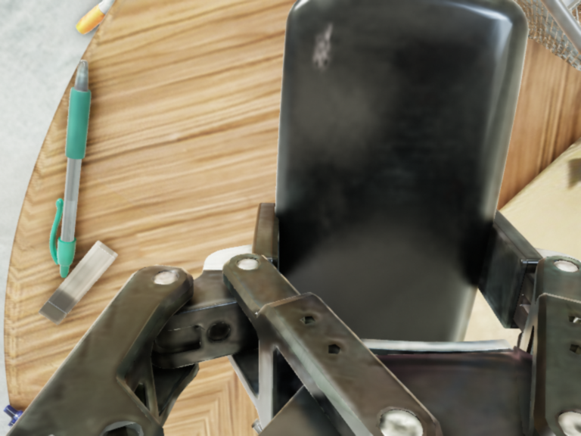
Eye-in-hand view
Taking depth into account, the green pen near (64,260) and pixel (116,74) are 12.4 cm apart.
The depth at the green pen near (64,260) is 32.6 cm.
For pixel (64,351) versus pixel (540,345), closer to the camera is pixel (540,345).
For pixel (116,74) versus pixel (384,429), the deeper object is pixel (116,74).
The estimated depth of pixel (486,176) from the camera is 13.4 cm.
The Euclidean distance from pixel (486,176) to pixel (540,345) measures 5.7 cm.
Measured from the camera, pixel (408,431) is 7.0 cm away.
A straight line from pixel (535,329) to pixel (384,429) would be 4.3 cm long.
